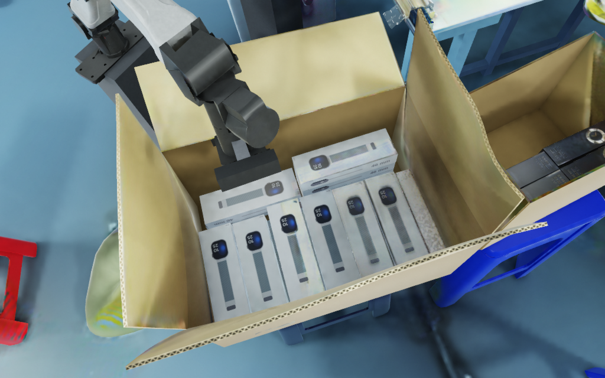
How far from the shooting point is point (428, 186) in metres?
0.845

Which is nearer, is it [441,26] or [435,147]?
[435,147]

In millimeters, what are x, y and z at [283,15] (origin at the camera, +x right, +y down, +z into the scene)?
(-64, -574, 1294)

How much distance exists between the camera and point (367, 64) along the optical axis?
0.814 metres

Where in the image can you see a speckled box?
(430, 228)

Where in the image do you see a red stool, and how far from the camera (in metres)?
[18, 332], 1.303 metres

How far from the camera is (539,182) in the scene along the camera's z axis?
0.739 meters

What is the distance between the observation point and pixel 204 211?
920 millimetres

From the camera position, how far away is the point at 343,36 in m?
0.820

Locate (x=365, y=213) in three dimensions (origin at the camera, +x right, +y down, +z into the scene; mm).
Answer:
(142, 55, 881)

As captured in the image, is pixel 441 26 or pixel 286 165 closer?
pixel 441 26

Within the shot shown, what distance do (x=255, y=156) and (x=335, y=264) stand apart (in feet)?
1.226

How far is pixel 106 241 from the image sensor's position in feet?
4.462

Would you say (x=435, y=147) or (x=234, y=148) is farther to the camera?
(x=435, y=147)

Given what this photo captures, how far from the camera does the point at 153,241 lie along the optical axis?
1.959 ft

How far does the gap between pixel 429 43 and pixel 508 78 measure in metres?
0.207

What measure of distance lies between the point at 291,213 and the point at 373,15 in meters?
0.466

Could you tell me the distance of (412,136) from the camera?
85.3 centimetres

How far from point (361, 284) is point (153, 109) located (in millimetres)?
545
